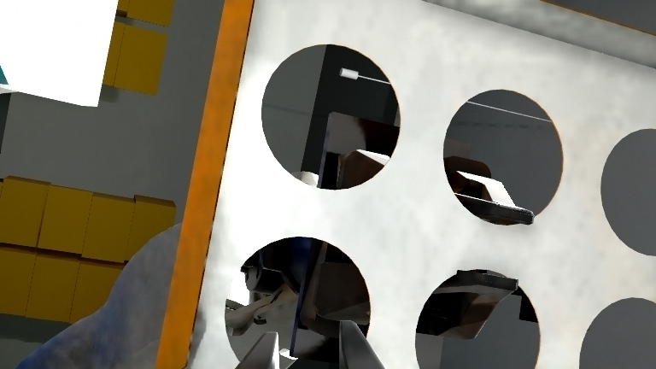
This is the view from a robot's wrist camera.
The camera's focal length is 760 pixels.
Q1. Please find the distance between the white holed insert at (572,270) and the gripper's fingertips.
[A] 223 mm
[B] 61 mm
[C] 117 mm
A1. C

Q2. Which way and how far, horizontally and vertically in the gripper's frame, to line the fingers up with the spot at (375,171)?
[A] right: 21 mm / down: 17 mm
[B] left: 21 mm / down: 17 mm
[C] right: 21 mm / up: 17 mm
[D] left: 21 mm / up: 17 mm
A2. A

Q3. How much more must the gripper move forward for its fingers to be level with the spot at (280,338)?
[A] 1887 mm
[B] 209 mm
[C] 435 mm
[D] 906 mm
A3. B

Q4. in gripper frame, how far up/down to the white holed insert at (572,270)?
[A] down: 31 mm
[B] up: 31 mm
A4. A

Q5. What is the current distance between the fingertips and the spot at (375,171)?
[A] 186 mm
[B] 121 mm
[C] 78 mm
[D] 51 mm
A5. B

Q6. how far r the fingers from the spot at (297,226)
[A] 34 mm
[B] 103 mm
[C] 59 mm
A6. C

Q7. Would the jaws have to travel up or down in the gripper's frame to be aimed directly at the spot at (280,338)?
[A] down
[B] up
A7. A

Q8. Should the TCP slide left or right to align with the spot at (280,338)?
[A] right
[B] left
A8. B

